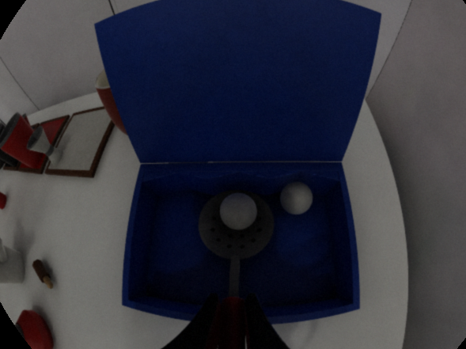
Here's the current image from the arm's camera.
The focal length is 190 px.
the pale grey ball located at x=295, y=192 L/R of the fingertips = right
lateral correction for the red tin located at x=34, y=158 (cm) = left: 37.1
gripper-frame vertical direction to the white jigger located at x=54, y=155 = up
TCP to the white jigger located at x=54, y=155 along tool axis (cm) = 11.4
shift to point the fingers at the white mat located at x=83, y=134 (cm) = left: 24.9 and up: 11.7
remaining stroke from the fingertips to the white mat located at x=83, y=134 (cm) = 14.7
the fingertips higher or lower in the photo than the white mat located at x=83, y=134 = lower
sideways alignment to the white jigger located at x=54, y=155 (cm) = left: 29.1
